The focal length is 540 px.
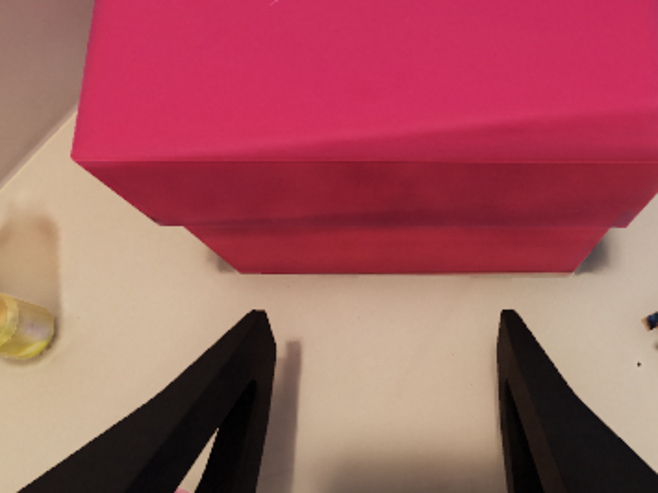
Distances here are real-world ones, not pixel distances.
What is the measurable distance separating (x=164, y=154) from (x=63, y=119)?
0.385 ft

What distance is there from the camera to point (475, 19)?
3.78 inches

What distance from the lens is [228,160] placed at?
3.77 inches

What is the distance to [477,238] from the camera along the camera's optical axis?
124 millimetres

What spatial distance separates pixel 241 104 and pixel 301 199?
2.0cm

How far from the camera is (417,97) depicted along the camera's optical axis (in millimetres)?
93

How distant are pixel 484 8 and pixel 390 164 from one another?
0.035 metres

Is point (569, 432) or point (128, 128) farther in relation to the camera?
point (128, 128)

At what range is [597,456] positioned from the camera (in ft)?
0.215

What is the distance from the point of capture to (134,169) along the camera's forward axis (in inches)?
4.02

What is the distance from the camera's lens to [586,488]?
0.199 feet

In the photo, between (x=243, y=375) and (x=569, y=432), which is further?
(x=243, y=375)

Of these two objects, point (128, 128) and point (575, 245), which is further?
point (575, 245)

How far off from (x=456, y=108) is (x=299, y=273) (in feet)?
0.278

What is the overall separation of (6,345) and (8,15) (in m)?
0.088

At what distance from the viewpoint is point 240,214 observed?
11.7 cm

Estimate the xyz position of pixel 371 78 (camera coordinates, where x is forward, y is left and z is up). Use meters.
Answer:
(0.096, -0.008, 0.029)

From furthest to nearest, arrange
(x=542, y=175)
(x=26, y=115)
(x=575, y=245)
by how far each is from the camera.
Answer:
1. (x=26, y=115)
2. (x=575, y=245)
3. (x=542, y=175)

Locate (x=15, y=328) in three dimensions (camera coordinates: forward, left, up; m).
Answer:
(0.159, 0.080, -0.022)

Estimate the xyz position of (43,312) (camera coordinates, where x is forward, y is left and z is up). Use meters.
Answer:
(0.171, 0.079, -0.019)

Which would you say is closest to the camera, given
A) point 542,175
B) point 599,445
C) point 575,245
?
point 599,445

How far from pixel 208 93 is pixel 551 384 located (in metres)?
0.076

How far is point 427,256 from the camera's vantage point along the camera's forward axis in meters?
0.140
